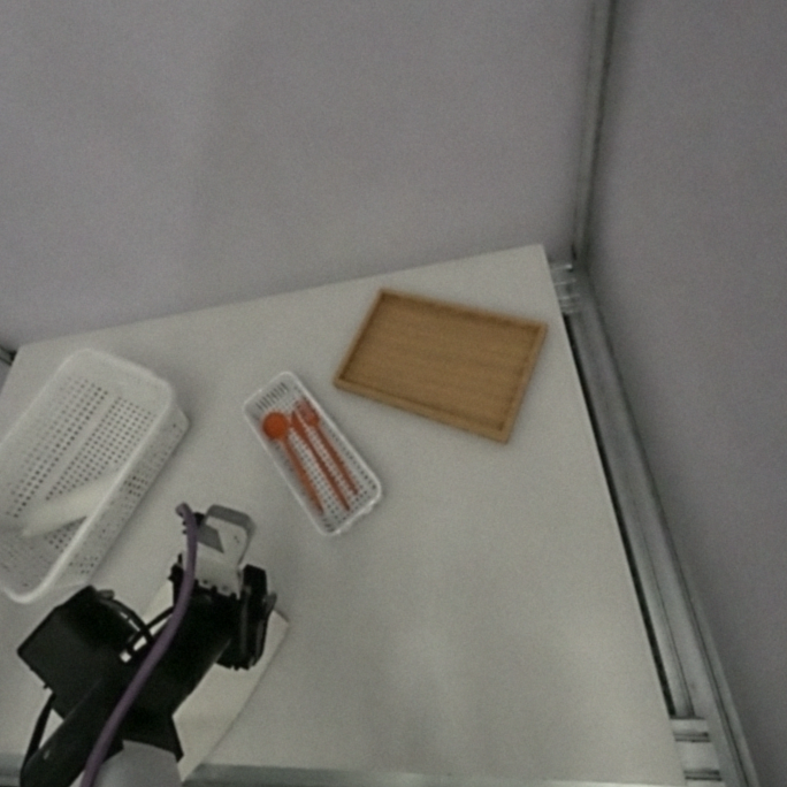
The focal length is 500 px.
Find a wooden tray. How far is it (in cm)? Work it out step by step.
Position in the image: (461, 423)
Edges: (333, 382), (508, 440)
Apparent size = √((508 − 333)² + (440 − 382)²) = 184 px
True size ≈ 27.6 cm
Distance from the camera = focal length × true size ÷ apparent size = 500 × 27.6 ÷ 184 = 75.0 cm
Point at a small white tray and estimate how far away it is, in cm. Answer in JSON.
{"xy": [292, 381], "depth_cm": 82.5}
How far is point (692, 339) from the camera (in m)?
0.50
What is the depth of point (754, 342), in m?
0.38
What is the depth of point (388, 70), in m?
0.59
